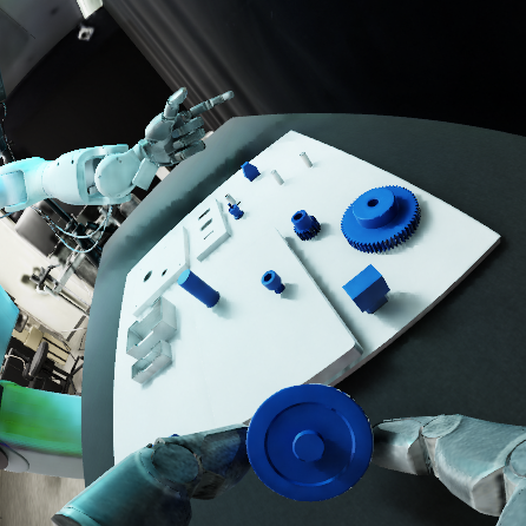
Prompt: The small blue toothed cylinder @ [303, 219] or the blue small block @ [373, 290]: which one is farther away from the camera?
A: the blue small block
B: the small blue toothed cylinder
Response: B: the small blue toothed cylinder

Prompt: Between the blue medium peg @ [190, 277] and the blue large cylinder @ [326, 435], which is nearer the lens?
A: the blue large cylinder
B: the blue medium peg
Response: A: the blue large cylinder

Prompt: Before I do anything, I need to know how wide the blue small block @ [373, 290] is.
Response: 0.8 inches

